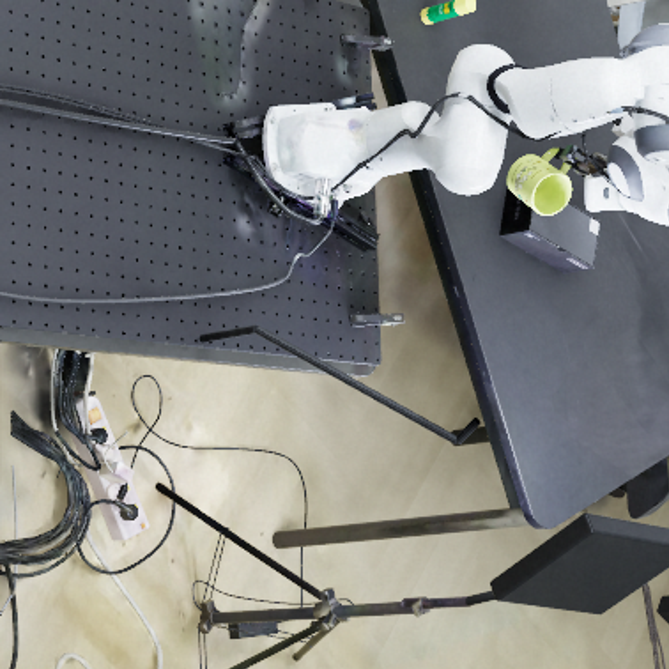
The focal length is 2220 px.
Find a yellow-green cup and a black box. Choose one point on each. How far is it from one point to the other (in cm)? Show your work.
Yellow-green cup: pixel (528, 177), depth: about 407.2 cm
Black box: pixel (521, 220), depth: about 421.2 cm
Gap in the image plane: about 7.1 cm
Depth gap = 421.2 - 407.2 = 14.0 cm
Straight-line distance = sqrt(gap in the image plane^2 + depth gap^2) = sqrt(7.1^2 + 14.0^2) = 15.7 cm
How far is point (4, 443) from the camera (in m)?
4.224
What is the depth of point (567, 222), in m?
4.277
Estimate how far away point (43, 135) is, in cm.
341.3
